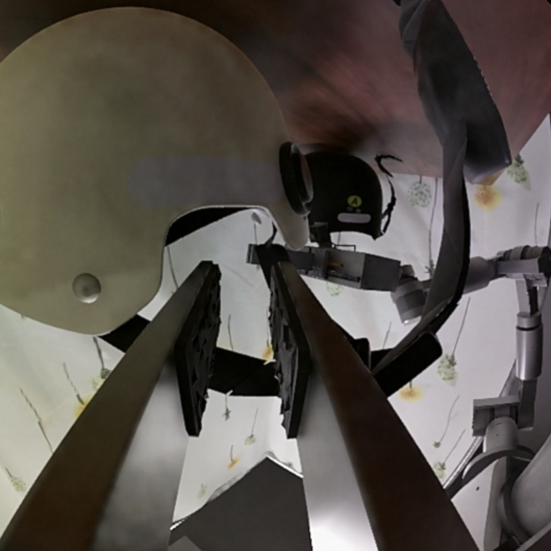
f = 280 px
[request] What's the distance from my viewpoint to the cream helmet at <67, 185>? Give it in cm. Just the number.
[reply] 6.2
[request] What's the distance from my viewpoint to the spot at <227, 375>? Give it in cm. Just the number.
[reply] 7.9
[request] What's the distance from my viewpoint to the spot at <306, 148>? Give it in cm. Just the number.
[reply] 52.9
[request] What's the distance from my viewpoint to the spot at <73, 167>? Give it in cm. Just the number.
[reply] 6.2
[request] What's the distance from my viewpoint to the spot at <410, 308>? Give it in cm. Just the number.
[reply] 44.9
[request] What's the distance from my viewpoint to the spot at <350, 174>? Give it in cm. Just the number.
[reply] 45.6
